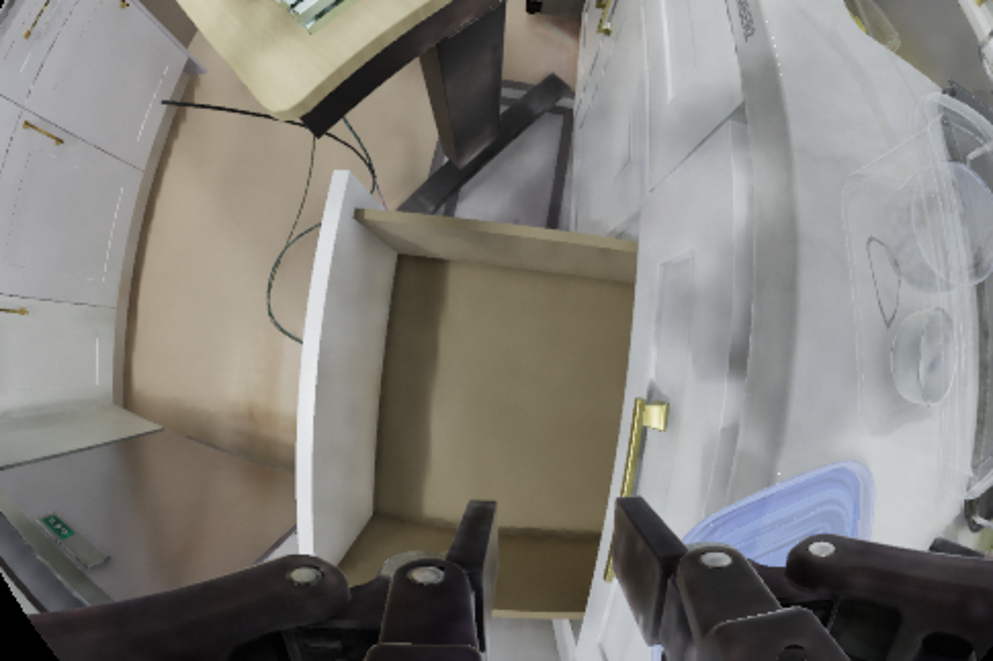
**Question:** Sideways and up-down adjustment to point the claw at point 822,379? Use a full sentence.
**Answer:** To face point 822,379 head-on, the hand should translate 4.7 inches right and 1.2 inches up.

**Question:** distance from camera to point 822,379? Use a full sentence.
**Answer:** The camera sees point 822,379 at a depth of 5.3 inches.

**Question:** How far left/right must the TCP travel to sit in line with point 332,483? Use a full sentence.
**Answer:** To be in line with point 332,483, the fingertips should slide 9.0 inches left.

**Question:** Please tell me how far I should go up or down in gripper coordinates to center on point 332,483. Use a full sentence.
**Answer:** The up/down offset of point 332,483 from the tool axis, in the gripper's frame, is 4.7 inches down.

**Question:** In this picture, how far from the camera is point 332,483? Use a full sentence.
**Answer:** Point 332,483 has a depth from the camera of 16.1 inches.

